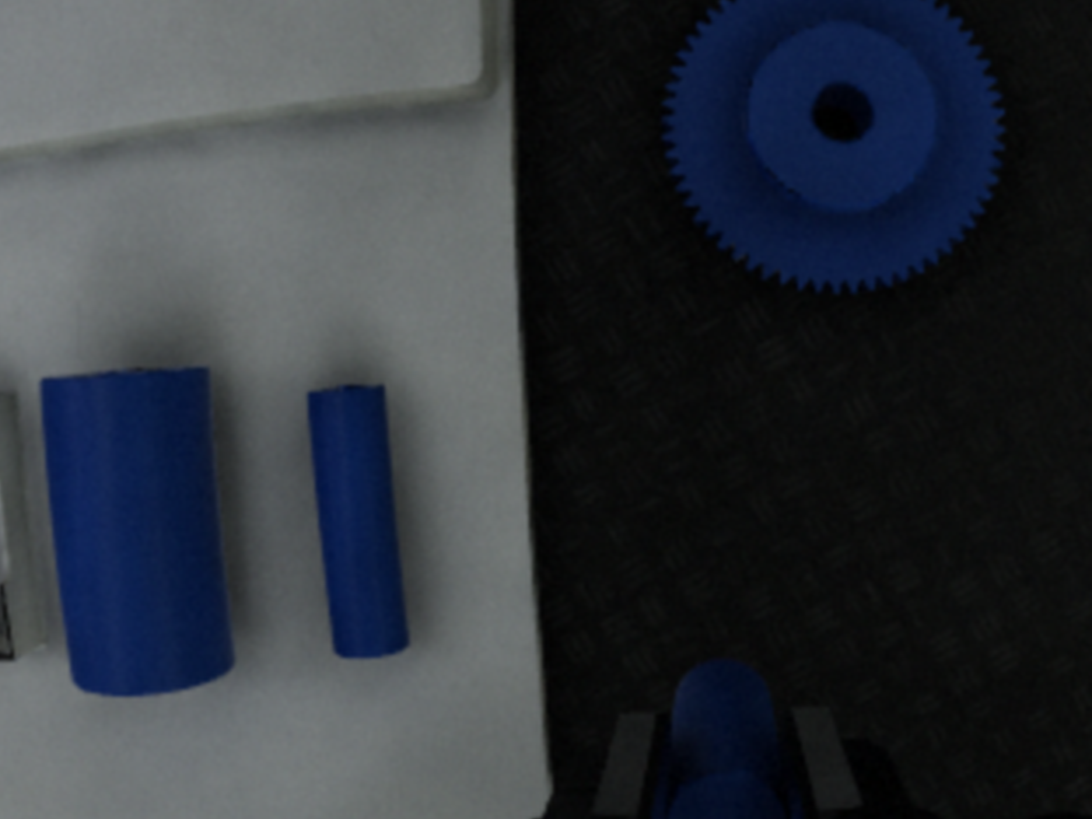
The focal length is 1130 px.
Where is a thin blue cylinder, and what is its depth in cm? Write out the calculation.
Location: (358, 582)
Edges: (344, 385), (371, 657)
Apparent size = √((371 − 344)² + (657 − 385)²) = 273 px
Actual size ≈ 5.0 cm
Distance = focal length × actual size ÷ apparent size = 1130 × 5.0 ÷ 273 = 20.7 cm
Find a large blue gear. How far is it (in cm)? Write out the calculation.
Location: (806, 215)
Edges: (665, 127), (1003, 127)
Apparent size = 1003 − 665 = 338 px
Actual size ≈ 6.2 cm
Distance = focal length × actual size ÷ apparent size = 1130 × 6.2 ÷ 338 = 20.7 cm
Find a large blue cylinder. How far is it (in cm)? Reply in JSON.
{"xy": [145, 603], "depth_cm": 18.3}
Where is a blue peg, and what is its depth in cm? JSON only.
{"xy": [726, 726], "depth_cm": 15.1}
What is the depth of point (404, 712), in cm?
21.6
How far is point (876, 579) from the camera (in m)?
0.217
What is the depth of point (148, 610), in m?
0.183
